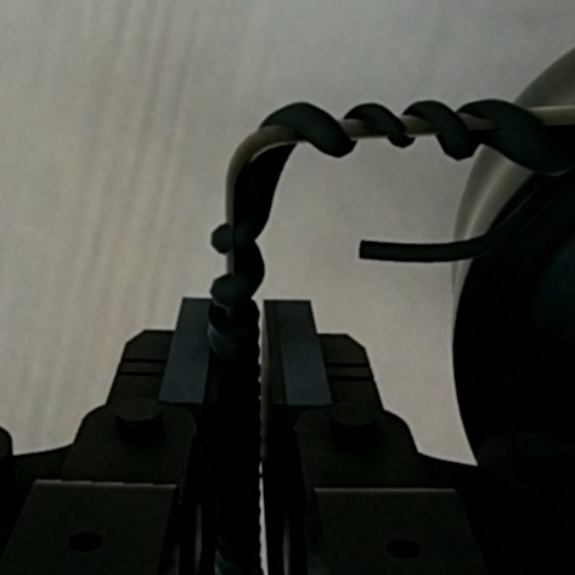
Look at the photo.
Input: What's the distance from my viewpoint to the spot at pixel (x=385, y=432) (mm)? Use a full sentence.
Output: The camera is separated from the spot at pixel (x=385, y=432) by 118 millimetres.
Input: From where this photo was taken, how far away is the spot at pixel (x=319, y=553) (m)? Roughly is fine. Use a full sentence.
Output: The depth of the spot at pixel (x=319, y=553) is 0.09 metres.
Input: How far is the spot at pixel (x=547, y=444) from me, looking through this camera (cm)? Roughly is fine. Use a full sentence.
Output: The spot at pixel (x=547, y=444) lies at roughly 11 centimetres from the camera.
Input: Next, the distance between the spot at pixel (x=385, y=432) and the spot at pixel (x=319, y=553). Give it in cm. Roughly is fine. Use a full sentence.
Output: As the crow flies, the spot at pixel (x=385, y=432) to the spot at pixel (x=319, y=553) is 3 centimetres.
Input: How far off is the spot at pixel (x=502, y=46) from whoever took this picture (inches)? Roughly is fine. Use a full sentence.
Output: Relative to the camera, the spot at pixel (x=502, y=46) sits at a depth of 10 inches.
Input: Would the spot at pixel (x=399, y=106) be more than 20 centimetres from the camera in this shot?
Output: Yes.
